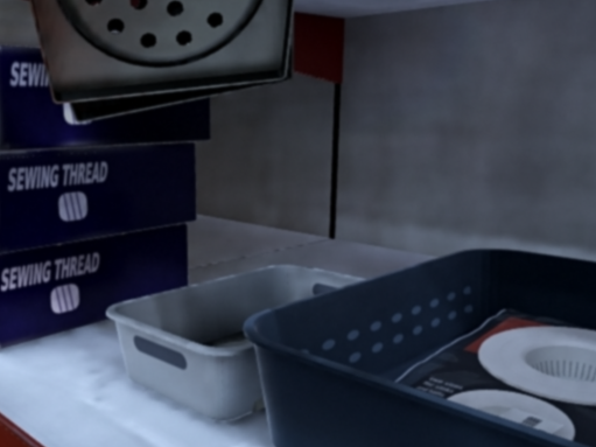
From the camera, the sewing thread box at pixel [98, 279] is more distant than the square drain grate at pixel [77, 76] by 28.9 cm.
Of point [251, 146] and point [365, 163], the one nearer the lens is point [365, 163].
From where the picture was taken, point [75, 168] is about 52.4 cm away.
